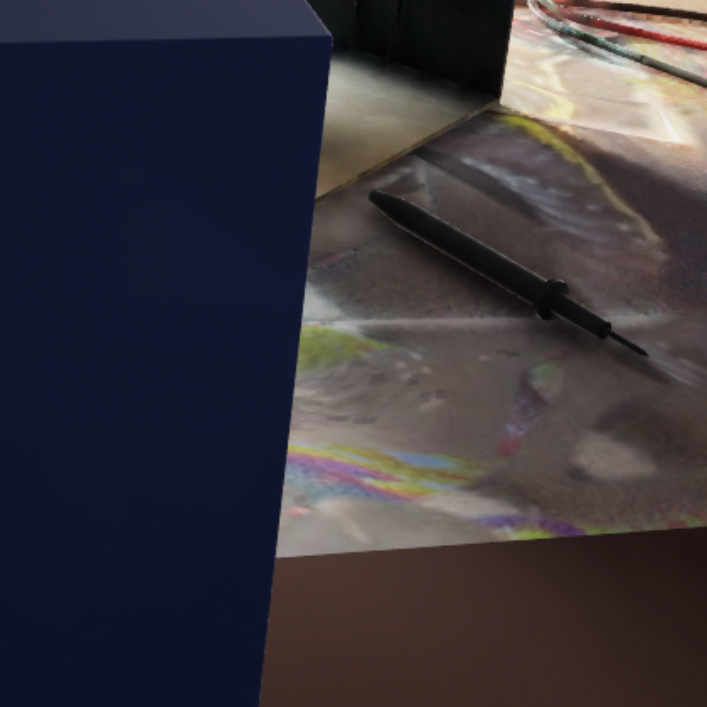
<question>Along the viewing direction, how far away is the black probe at pixel (497, 271)?</question>
<answer>Approx. 66.4 centimetres</answer>
<question>Along the viewing direction, how far away is the point at (175, 206)?</question>
<answer>Approx. 32.4 centimetres</answer>
<question>Along the viewing direction, how far away is the point at (148, 477)?</question>
<answer>Approx. 34.6 centimetres</answer>
